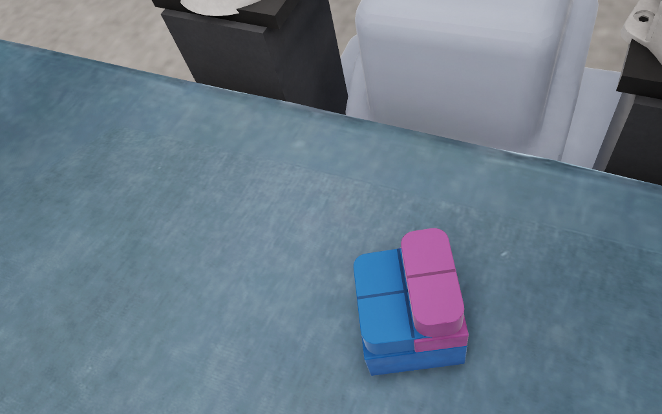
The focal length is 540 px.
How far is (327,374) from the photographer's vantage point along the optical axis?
1.184ft

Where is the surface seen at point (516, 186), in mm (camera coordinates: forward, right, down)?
(414, 143, -16)

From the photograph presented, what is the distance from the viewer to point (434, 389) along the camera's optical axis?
34.4 cm

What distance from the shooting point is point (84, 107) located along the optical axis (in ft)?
1.807

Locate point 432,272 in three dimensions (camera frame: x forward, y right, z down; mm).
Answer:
(304, 57, 37)

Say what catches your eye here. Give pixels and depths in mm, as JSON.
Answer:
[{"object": "blue block", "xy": [379, 287], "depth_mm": 325}, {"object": "pink block", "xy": [430, 264], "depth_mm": 307}]

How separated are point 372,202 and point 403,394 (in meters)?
0.150

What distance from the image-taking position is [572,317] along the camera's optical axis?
13.92 inches

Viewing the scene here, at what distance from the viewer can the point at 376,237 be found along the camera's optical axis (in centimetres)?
41.1

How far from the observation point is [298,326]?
1.256ft

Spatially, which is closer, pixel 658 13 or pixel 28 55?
pixel 658 13

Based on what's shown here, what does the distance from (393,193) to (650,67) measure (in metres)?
0.233

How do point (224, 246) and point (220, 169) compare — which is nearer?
point (224, 246)

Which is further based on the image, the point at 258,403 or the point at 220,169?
the point at 220,169

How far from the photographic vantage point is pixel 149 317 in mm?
407

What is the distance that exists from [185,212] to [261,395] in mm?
173

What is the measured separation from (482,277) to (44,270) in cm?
35.4

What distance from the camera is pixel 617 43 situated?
1.482 m
